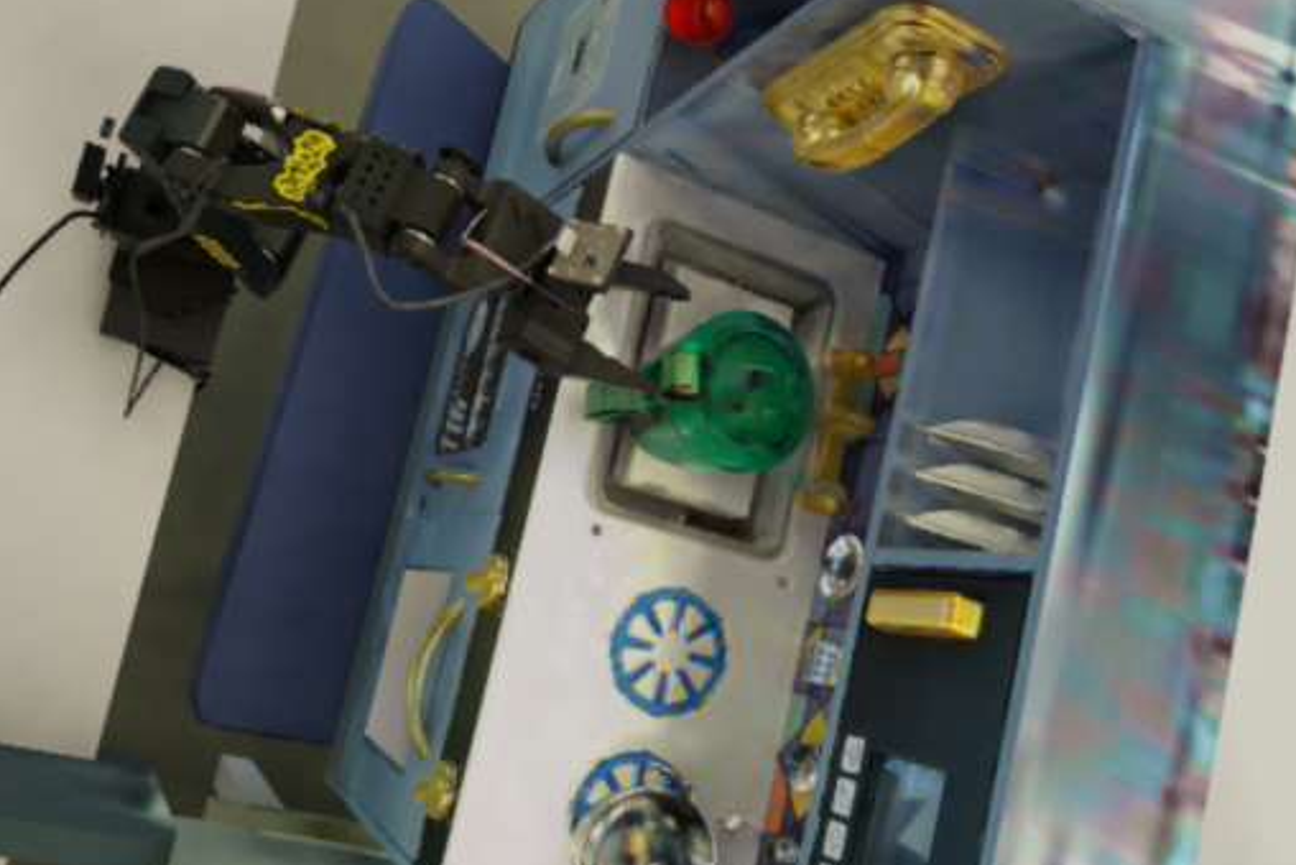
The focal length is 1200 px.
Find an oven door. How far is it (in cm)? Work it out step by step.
Pixel: (399, 725)
Edge pixels: (375, 823), (451, 516)
Apparent size = √((451 − 375)² + (823 − 516)²) = 316 px
Real size ≈ 25.4 cm
Distance = focal length × real size / apparent size = 1200 × 25.4 / 316 = 96.5 cm
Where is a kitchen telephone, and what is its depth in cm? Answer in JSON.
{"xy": [850, 85], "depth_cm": 64.6}
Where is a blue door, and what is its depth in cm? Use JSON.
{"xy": [590, 93], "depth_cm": 94.4}
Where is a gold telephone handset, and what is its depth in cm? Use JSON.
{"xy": [917, 75], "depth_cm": 59.5}
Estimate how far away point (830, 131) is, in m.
0.682
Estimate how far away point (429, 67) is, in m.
1.219
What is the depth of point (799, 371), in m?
0.762
